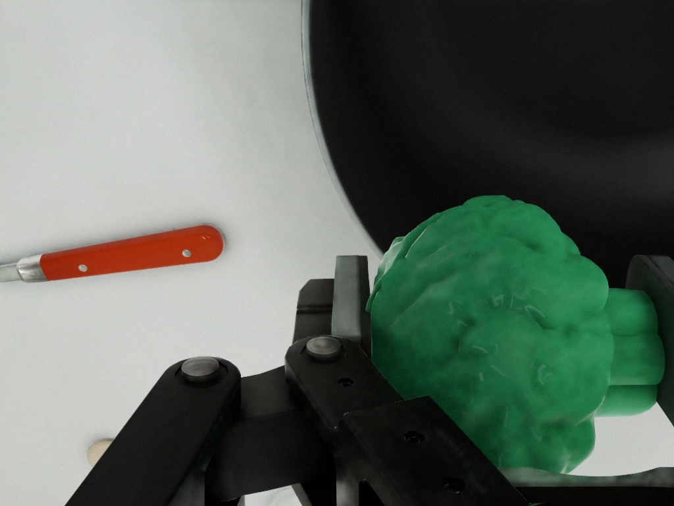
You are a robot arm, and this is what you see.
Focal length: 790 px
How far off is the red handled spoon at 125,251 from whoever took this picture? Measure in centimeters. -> ~36.1 cm
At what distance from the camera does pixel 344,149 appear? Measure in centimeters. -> ~23.7 cm
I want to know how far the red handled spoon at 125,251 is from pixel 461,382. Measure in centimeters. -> ~26.6 cm
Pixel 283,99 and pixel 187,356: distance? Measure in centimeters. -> ~15.8 cm
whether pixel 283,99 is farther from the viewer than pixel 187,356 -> no
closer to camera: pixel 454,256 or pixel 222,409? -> pixel 222,409
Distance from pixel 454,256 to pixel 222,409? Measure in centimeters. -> ~4.6 cm
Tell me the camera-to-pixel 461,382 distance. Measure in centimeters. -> ~12.1 cm
